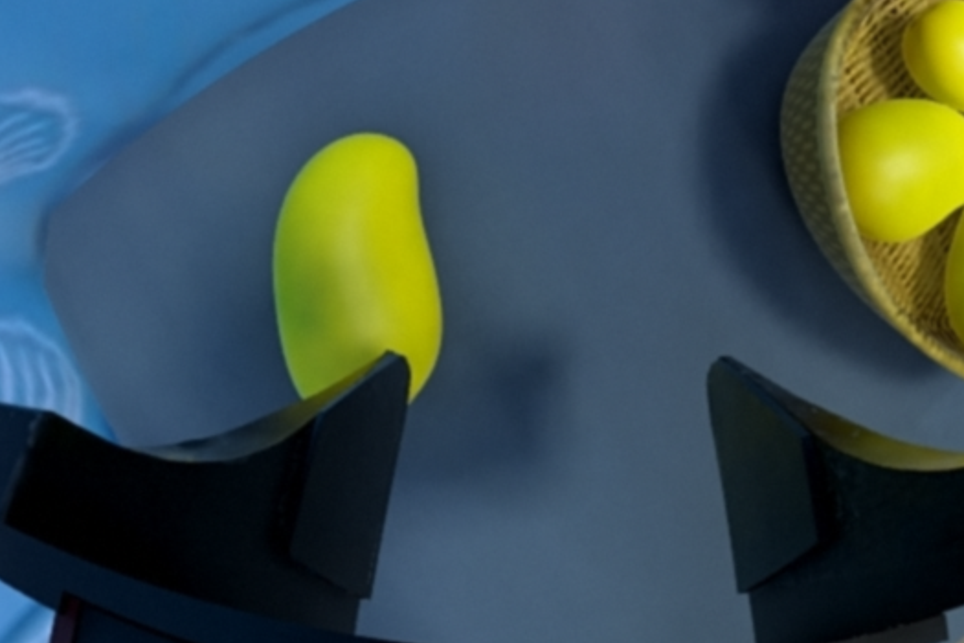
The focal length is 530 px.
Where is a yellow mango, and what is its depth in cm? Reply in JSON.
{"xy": [386, 300], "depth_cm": 18.0}
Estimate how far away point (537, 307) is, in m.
0.235
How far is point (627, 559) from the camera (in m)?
0.261
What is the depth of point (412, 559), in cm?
25.5
